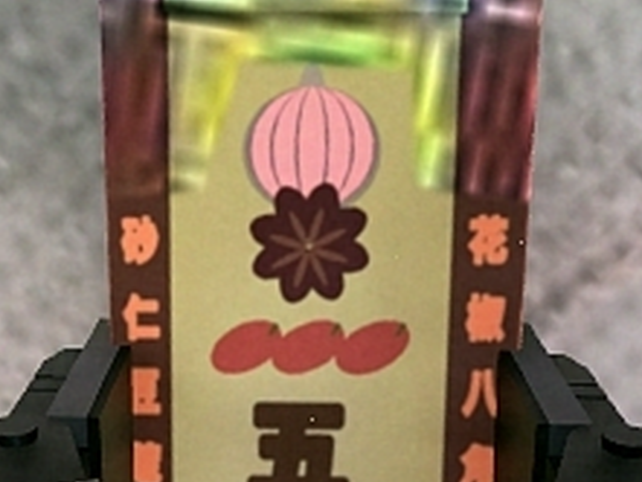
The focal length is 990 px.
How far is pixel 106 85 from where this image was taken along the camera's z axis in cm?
13.1

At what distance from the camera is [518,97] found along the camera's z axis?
0.133 meters

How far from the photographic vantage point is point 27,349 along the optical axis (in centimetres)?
20.6

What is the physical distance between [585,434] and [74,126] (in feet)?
0.401

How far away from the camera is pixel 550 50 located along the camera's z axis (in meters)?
0.201

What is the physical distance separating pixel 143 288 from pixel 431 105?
4.7 cm

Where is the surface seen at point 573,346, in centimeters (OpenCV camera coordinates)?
(5.4, 2.3, 21.9)

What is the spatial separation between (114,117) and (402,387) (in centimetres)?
5.5

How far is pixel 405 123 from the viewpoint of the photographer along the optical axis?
133 millimetres

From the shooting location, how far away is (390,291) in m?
0.138

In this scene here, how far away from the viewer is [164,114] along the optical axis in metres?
0.132

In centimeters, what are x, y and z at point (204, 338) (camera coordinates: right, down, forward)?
(-1.6, 1.4, 13.8)

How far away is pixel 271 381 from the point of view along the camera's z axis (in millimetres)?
140

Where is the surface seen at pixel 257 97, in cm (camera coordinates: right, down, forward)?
(-0.9, -1.9, 13.2)

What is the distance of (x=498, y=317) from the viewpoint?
0.139 m
